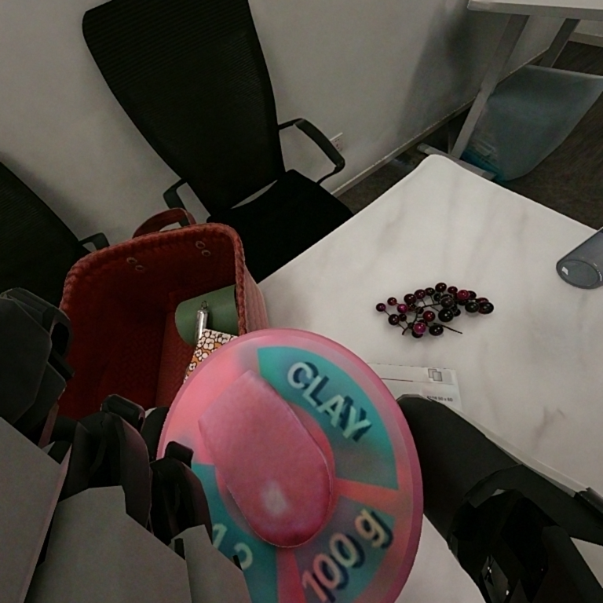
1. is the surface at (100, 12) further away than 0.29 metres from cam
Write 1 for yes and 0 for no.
1
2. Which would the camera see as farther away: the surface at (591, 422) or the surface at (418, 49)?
the surface at (418, 49)
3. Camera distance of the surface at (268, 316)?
~0.441 metres
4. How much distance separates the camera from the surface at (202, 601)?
~0.025 metres
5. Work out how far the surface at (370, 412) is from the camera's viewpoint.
~0.062 metres
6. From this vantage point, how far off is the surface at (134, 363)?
~0.379 metres
